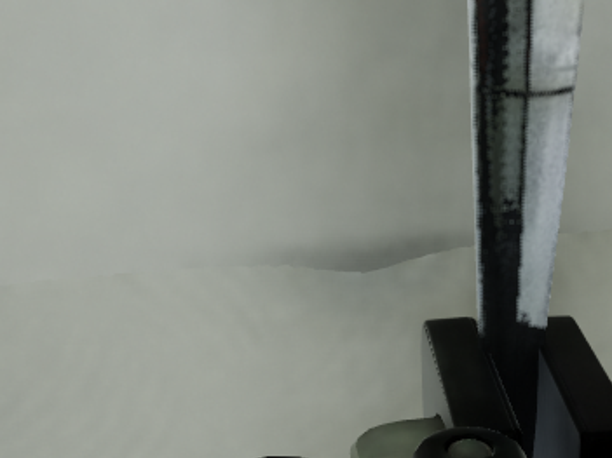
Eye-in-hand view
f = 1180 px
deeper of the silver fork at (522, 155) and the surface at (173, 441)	surface at (173, 441)
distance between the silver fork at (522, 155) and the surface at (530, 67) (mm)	11
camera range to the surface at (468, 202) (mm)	258
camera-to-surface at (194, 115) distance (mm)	253
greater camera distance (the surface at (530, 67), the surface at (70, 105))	surface at (70, 105)
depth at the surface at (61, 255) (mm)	257
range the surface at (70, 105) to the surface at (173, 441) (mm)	78
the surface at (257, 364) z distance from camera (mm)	261
